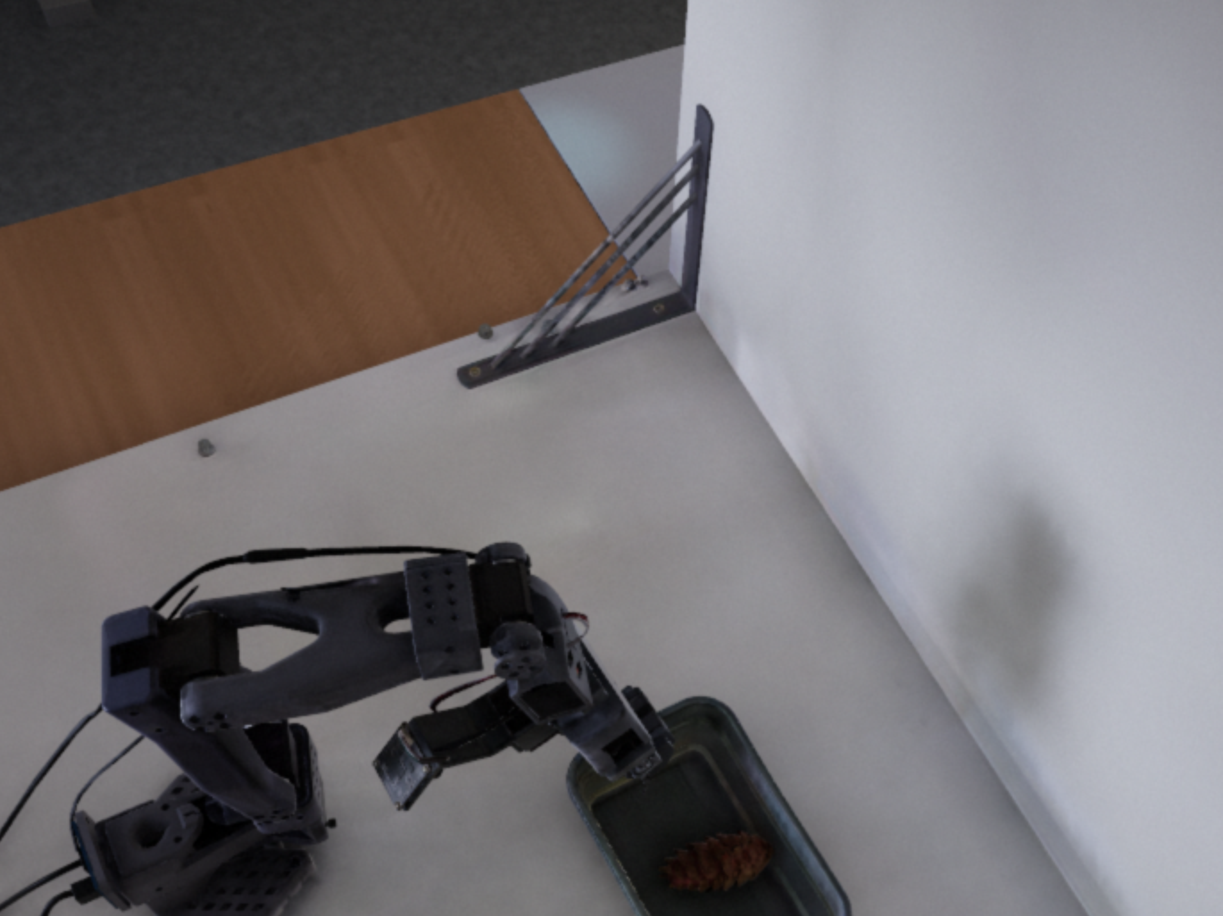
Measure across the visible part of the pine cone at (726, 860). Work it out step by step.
True span ≈ 6.7 cm
Opposite edges: (658, 867), (771, 856)
Span in the image = √((771 - 658)² + (867 - 856)²) = 114 px
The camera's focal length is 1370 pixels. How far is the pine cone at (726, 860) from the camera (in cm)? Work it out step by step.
Depth = focal length · true span / span in the image = 1370 · 6.7 / 114 = 80.5 cm
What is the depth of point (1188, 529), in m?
0.63
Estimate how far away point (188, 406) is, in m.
0.98
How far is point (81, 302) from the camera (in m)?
1.01
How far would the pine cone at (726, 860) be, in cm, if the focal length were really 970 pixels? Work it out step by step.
Depth = focal length · true span / span in the image = 970 · 6.7 / 114 = 57.0 cm
